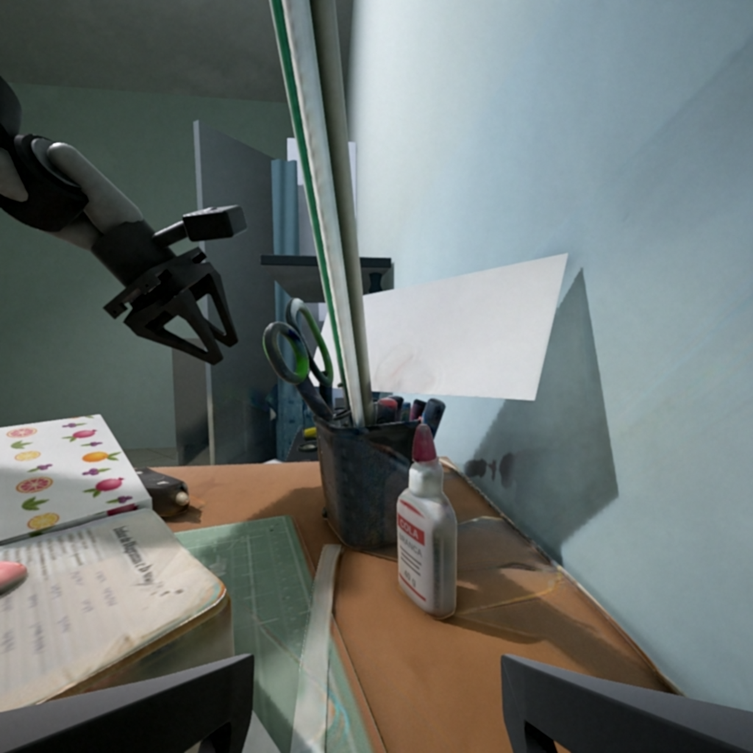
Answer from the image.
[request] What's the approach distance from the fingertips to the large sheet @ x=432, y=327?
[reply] About 21.7 centimetres.
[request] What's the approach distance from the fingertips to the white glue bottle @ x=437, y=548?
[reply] About 13.1 centimetres.
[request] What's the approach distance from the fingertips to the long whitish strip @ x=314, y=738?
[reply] About 7.3 centimetres.
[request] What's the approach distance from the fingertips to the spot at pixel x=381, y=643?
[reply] About 12.6 centimetres.
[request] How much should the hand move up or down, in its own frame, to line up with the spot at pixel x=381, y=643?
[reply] 5.3 centimetres down.
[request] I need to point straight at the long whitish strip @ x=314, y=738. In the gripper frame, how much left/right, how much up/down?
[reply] 2.5 centimetres left, 6.2 centimetres down.
